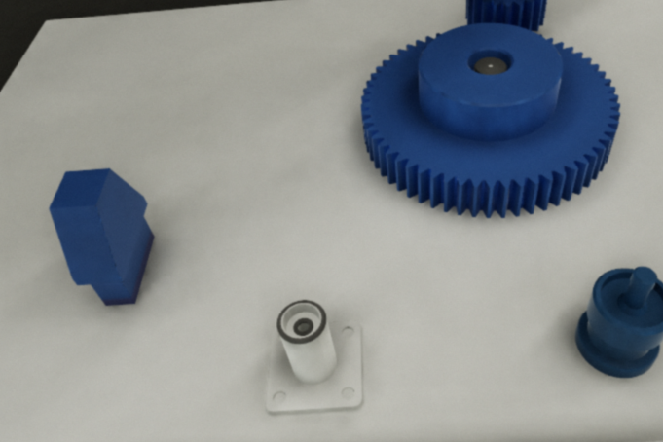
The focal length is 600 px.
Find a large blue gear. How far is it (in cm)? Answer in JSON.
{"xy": [552, 132], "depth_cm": 13.8}
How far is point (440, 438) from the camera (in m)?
0.103
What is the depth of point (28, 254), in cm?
13.8
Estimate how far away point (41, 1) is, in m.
0.236
